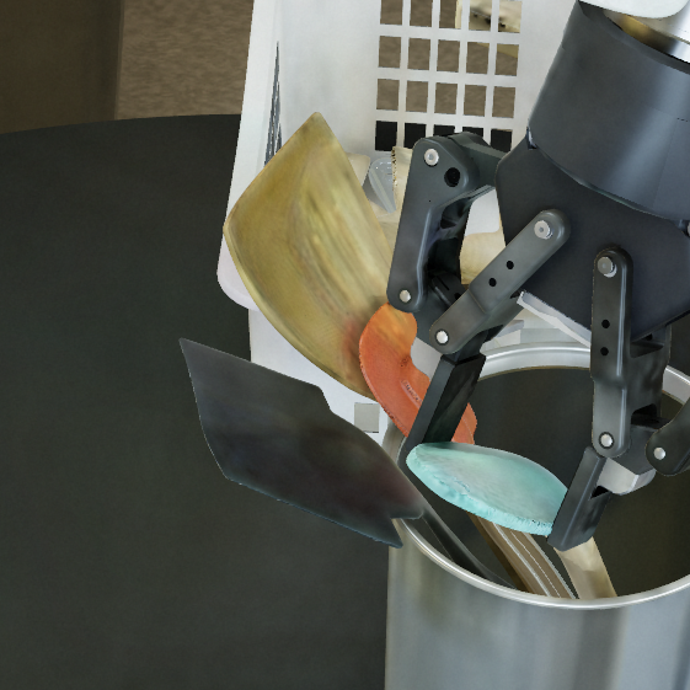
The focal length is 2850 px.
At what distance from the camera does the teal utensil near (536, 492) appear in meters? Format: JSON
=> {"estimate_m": 0.942}
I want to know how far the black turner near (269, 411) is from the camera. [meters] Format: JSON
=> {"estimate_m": 1.025}
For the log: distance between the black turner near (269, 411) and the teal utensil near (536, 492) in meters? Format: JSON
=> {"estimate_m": 0.126}
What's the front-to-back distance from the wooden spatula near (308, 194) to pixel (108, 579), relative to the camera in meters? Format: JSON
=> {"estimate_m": 0.177}
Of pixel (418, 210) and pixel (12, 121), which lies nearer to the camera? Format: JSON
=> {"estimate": "pixel (418, 210)"}
